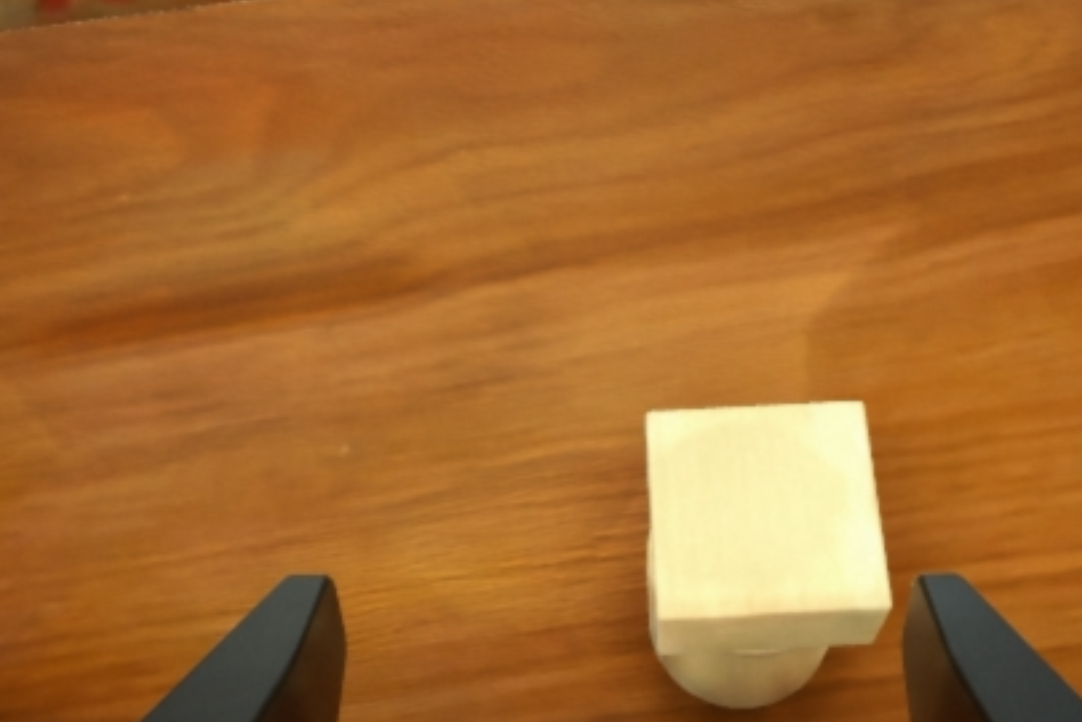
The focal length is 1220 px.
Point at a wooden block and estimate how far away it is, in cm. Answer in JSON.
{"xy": [792, 490], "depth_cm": 15.7}
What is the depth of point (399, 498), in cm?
20.7
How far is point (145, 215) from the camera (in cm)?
23.3
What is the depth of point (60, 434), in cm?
21.4
